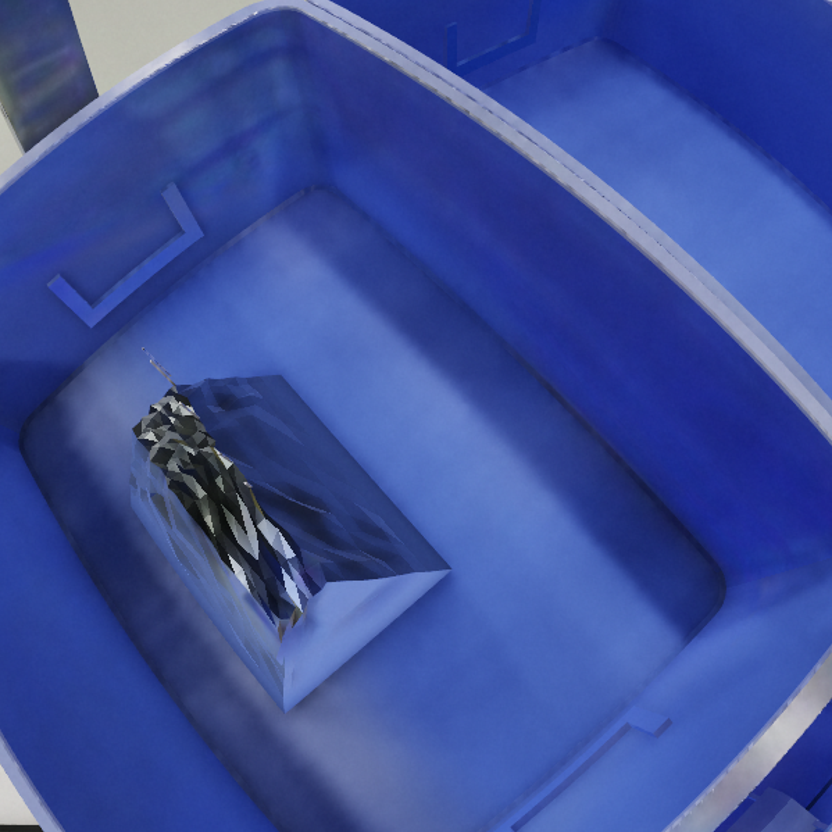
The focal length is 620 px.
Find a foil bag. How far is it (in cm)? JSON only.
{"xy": [297, 539], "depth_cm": 25.8}
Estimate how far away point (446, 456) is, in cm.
37.1
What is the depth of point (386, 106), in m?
0.276
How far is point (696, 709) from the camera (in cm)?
24.5
